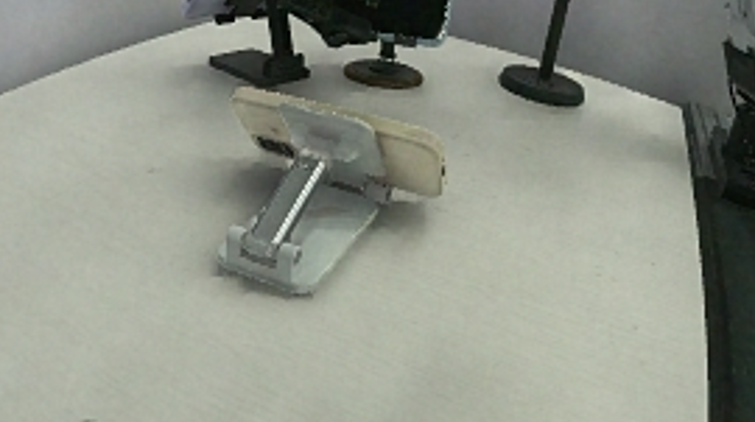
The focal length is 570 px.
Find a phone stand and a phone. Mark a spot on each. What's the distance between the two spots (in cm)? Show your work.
Phone stand: pixel (314, 213), depth ≈ 37.1 cm
Phone: pixel (253, 110), depth ≈ 36.2 cm
Gap across the image ≈ 8.0 cm
Depth gap = 37.1 − 36.2 = 0.9 cm
Distance = √(gap across the image² + depth gap²) = √(8.0² + 0.9²) = 8.1 cm
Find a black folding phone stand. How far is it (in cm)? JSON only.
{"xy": [255, 62], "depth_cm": 61.5}
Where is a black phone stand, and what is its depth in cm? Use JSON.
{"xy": [566, 88], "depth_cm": 67.4}
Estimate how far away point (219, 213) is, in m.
0.371
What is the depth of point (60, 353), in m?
0.251
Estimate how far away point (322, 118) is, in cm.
33.0
